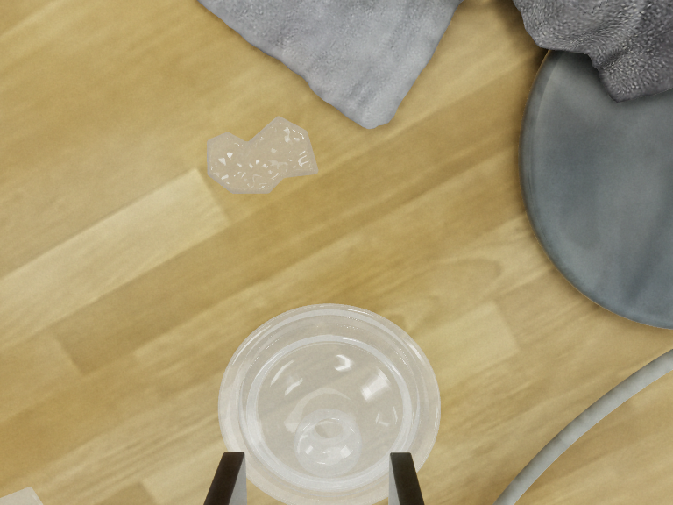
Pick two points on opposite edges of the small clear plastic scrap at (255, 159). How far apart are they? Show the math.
Actual size ≈ 4.4 cm
Opposite edges: (207, 175), (310, 143)
Size in the image = sqrt((310 - 207)^2 + (175 - 143)^2) = 108 px
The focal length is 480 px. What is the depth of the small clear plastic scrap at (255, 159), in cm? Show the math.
Distance from the camera = focal length * actual size / size in the image = 480 * 4.4 / 108 = 19.6 cm
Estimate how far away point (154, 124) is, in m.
0.192
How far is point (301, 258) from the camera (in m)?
0.200
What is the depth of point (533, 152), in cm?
18.5
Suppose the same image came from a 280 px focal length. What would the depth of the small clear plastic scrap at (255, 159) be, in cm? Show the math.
Distance from the camera = focal length * actual size / size in the image = 280 * 4.4 / 108 = 11.4 cm
